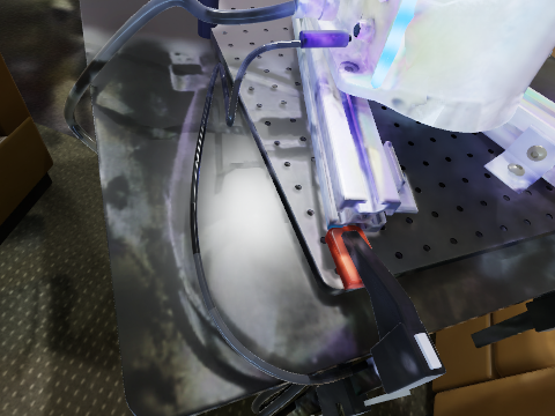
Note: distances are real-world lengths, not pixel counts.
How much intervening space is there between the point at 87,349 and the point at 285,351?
82.6 centimetres

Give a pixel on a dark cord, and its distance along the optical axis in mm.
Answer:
(230, 109), 263 mm

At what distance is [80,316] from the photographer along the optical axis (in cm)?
88.0

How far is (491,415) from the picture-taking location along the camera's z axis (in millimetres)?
682

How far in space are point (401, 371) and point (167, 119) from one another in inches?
10.81

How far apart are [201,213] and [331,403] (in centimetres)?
18.6

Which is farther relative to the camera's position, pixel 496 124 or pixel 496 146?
pixel 496 146

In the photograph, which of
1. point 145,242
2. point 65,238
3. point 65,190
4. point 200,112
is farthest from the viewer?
point 65,190

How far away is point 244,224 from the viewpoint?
27.4 cm

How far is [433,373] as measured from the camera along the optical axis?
0.19 m

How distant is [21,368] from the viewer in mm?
786

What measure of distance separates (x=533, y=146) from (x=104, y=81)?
1.333 feet

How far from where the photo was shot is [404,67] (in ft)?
0.85

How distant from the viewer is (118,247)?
0.796 feet

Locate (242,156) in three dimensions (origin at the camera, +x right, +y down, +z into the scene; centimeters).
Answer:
(-3.3, -4.6, 31.4)

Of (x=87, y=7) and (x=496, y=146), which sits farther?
(x=87, y=7)

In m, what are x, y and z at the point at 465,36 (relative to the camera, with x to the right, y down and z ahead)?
(0.118, -0.109, 0.235)

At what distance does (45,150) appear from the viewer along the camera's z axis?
97.6cm
